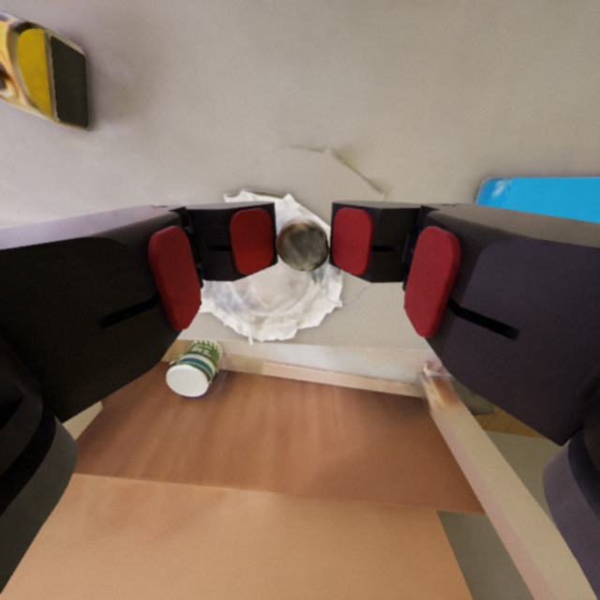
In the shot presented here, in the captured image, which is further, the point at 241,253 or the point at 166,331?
the point at 241,253

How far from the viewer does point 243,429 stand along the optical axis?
3.082 feet

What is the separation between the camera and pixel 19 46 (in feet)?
0.50

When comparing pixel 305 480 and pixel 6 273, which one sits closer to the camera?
pixel 6 273

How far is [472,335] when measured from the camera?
57 mm

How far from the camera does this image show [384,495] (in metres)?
0.83

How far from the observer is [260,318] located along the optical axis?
303 millimetres

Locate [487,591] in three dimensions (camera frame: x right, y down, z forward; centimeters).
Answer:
(66.9, 103.6, 79.3)

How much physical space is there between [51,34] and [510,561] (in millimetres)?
1744

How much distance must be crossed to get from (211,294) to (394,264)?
235 mm

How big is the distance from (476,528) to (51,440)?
5.047 ft

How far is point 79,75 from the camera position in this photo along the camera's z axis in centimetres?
19.2

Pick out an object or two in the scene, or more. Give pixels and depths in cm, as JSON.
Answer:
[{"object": "yellow tape measure", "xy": [40, 64], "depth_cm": 16.7}, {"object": "white lidded green bucket", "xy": [201, 354], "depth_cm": 98.4}]

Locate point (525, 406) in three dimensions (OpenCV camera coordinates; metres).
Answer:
(0.052, 0.025, 0.052)

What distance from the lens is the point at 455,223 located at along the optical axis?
6.4cm

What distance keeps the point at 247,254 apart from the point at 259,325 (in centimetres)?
19.5

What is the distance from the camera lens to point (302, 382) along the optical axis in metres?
1.22

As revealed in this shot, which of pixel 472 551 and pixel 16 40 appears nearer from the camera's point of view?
pixel 16 40
